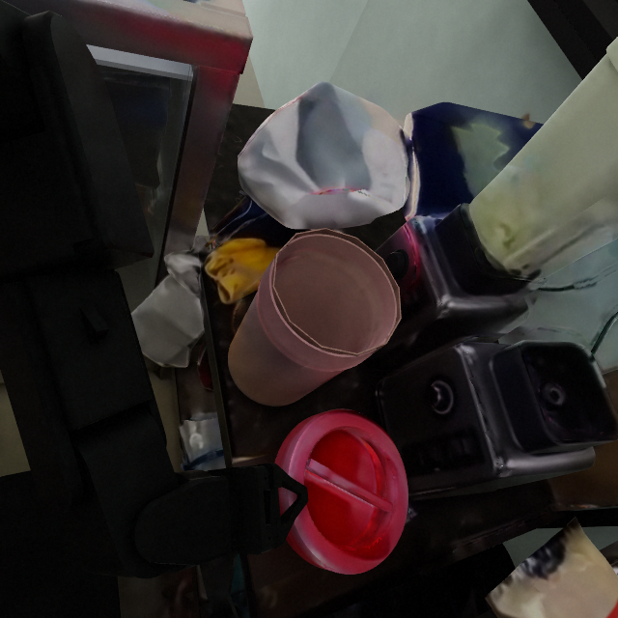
**Question:** Which is farther from the spot the photo was taken from, the point at (211, 577) or the black machine @ (495, 409)?
A: the black machine @ (495, 409)
B: the point at (211, 577)
**Answer:** A

**Question:** depth of the yellow cloth @ (234, 278)
A: 45.9cm
B: 68.1cm
**Answer:** B

**Question:** What's the distance between the plastic jar @ (341, 321) and the big white bag @ (361, 172)?
A: 14.5cm
B: 22.1cm
**Answer:** B

